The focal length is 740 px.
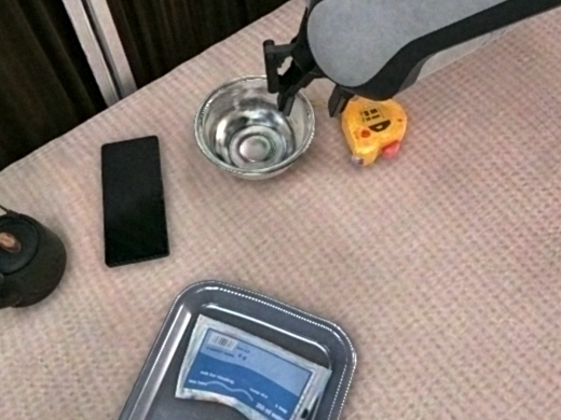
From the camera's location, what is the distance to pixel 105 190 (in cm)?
83.9

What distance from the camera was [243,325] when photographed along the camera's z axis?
2.517 feet

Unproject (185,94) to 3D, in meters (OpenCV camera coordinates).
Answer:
(-0.120, -0.145, 0.909)

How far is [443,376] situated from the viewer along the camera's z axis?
74.1cm

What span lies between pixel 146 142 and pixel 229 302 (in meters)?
0.23

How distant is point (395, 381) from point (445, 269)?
0.425 feet

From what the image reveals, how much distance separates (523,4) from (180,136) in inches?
21.26

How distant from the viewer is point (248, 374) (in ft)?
2.40

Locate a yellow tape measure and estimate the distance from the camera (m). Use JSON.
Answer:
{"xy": [380, 129], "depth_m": 0.837}

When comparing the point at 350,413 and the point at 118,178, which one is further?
the point at 118,178

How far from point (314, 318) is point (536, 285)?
0.743ft

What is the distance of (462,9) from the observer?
428 millimetres

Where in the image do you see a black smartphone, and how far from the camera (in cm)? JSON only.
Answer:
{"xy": [127, 207], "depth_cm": 82.8}

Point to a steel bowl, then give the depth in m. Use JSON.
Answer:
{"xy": [230, 140], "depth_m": 0.872}

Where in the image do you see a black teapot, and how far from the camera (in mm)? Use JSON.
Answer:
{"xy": [31, 282], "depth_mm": 751}

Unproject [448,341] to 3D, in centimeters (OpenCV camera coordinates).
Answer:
(16.1, 12.7, 75.6)

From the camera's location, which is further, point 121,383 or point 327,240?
point 327,240

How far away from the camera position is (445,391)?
2.409 feet

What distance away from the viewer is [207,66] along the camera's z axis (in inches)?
36.55

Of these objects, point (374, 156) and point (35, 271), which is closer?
point (35, 271)

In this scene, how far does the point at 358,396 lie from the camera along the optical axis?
28.90 inches
